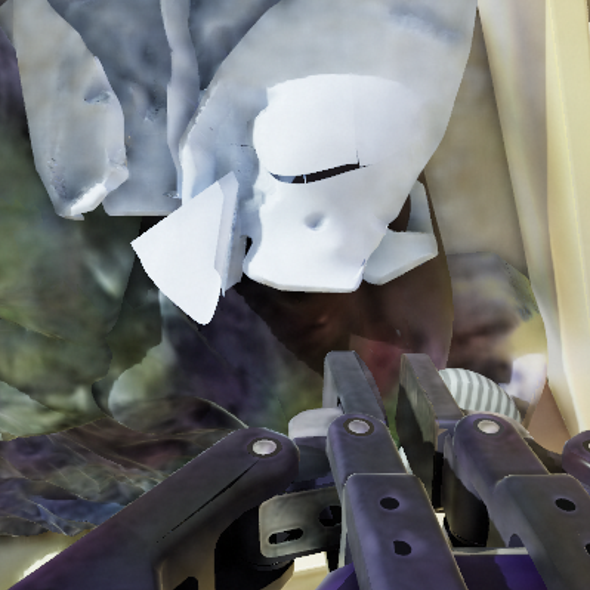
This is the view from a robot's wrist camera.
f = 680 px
Q: Has pixel (441, 284) got more than 22cm of space between it and the camera?
A: Yes.
Q: Compared to pixel (571, 194), how much farther from the lens is pixel (154, 321)?
A: 6cm.
Q: So which is further, pixel (14, 201) or pixel (289, 528)?
A: Pixel (14, 201).
Q: What's the distance from my viewpoint to pixel (86, 27)?
A: 27cm.
Q: Distance of pixel (447, 447) from camera < 30cm?
A: Yes.
Q: How far would I have to move to get from pixel (571, 194) to pixel (14, 201) in a straight line?
A: 24cm.
